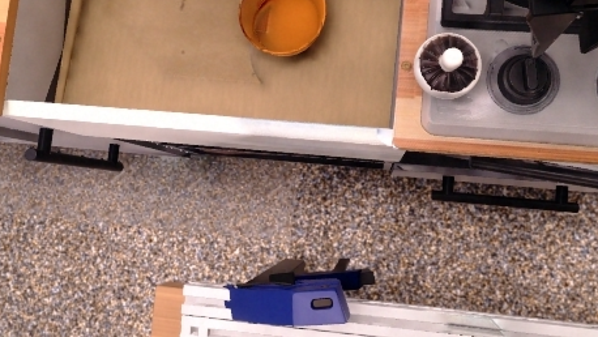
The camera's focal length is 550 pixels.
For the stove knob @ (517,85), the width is 34 mm.
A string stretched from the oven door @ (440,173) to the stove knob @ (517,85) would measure 380 mm.
